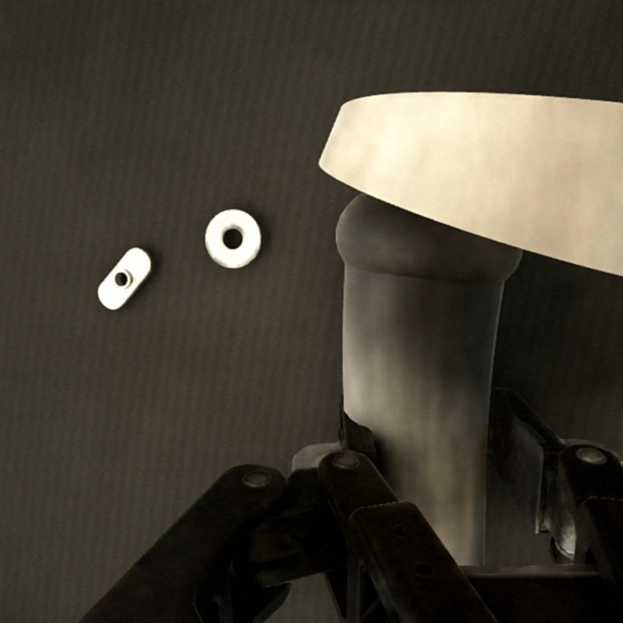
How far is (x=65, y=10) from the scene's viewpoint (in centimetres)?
19.9

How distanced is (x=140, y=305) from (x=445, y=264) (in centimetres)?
11.8

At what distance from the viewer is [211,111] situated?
195mm

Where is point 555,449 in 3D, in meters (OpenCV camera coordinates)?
(0.054, 0.030, 0.129)

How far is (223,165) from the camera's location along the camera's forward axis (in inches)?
7.71

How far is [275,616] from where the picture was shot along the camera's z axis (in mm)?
202

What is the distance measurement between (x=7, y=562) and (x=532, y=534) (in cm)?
18.9

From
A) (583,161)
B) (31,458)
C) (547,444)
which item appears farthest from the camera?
(31,458)

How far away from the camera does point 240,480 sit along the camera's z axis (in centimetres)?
11.6

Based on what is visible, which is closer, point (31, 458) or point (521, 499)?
point (521, 499)

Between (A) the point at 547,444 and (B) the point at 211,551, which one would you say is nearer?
(B) the point at 211,551

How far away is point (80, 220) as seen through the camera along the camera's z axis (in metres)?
0.21

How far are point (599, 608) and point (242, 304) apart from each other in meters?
0.14

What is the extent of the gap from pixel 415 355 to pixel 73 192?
140 millimetres

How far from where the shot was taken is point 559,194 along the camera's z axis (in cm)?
7.9

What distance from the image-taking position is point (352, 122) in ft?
0.34

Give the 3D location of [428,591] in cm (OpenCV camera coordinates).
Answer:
(1.6, 3.8, 7.9)
